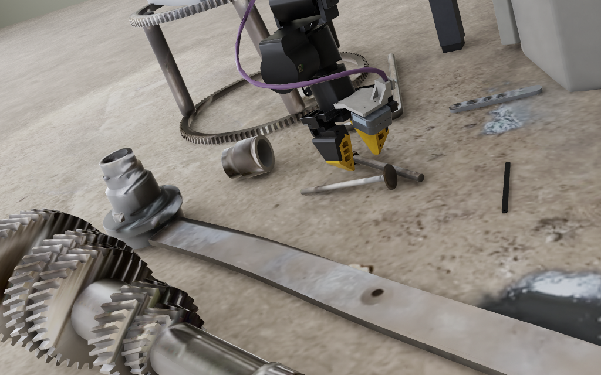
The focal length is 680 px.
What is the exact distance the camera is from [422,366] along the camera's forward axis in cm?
60.4

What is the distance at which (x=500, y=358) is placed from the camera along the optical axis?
566mm

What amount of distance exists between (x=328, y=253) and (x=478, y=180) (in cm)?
21.2

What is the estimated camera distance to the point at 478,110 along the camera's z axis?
3.450 feet

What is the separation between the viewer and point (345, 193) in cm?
95.2

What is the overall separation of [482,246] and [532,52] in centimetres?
53.4

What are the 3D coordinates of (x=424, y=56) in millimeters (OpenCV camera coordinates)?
(249, -263, 1371)

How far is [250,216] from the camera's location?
0.987 meters

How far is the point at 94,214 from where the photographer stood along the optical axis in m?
1.204

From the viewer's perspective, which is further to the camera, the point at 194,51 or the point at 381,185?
the point at 194,51

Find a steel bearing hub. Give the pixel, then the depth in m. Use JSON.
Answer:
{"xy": [140, 211], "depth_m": 0.988}

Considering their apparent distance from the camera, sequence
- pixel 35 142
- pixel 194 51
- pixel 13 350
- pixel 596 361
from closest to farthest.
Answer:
pixel 596 361 → pixel 13 350 → pixel 35 142 → pixel 194 51

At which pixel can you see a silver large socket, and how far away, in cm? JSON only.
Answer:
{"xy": [242, 163], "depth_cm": 108.1}

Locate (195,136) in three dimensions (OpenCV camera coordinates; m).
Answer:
(-0.208, -0.102, 1.360)

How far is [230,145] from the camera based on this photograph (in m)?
1.286

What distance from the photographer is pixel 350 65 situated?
4.871 feet

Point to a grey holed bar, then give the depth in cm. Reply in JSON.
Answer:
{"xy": [455, 109], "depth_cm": 106.7}

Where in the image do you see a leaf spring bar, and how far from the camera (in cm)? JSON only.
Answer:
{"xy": [517, 341], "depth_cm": 57.6}

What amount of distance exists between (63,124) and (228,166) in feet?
3.208

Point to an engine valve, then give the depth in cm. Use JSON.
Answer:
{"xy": [388, 177], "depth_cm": 90.5}

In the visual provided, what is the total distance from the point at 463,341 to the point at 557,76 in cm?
58.7

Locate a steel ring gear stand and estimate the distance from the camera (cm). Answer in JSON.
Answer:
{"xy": [293, 108], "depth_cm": 125.6}

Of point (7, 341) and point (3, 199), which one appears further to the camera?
point (3, 199)
